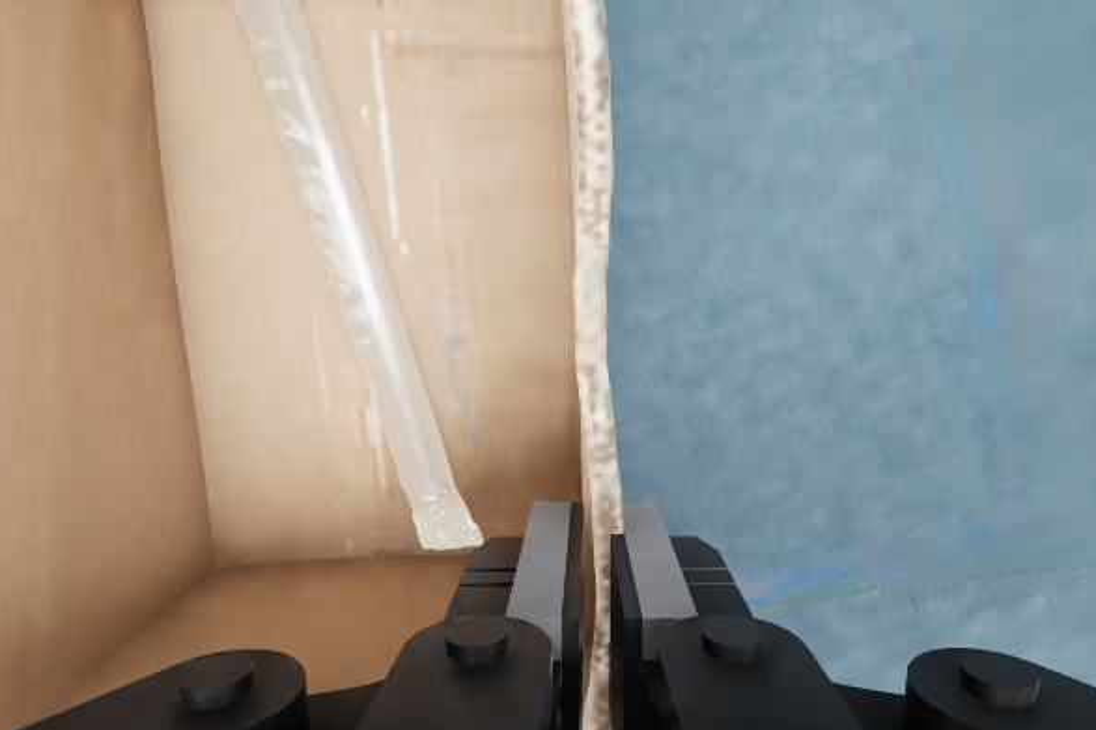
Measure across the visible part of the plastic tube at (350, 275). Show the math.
Physical span ≈ 1.7 cm
Endpoints: (330, 282), (384, 264)
Span in the image = √((384 - 330)² + (282 - 264)²) = 57 px
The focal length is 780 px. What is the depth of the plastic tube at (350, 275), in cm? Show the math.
Distance from the camera = focal length · physical span / span in the image = 780 · 1.7 / 57 = 23.3 cm
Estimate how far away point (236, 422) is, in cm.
24.6
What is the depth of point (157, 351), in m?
0.226
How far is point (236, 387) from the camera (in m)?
0.244
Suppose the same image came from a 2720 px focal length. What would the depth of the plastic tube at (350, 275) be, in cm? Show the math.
Distance from the camera = focal length · physical span / span in the image = 2720 · 1.7 / 57 = 81.1 cm
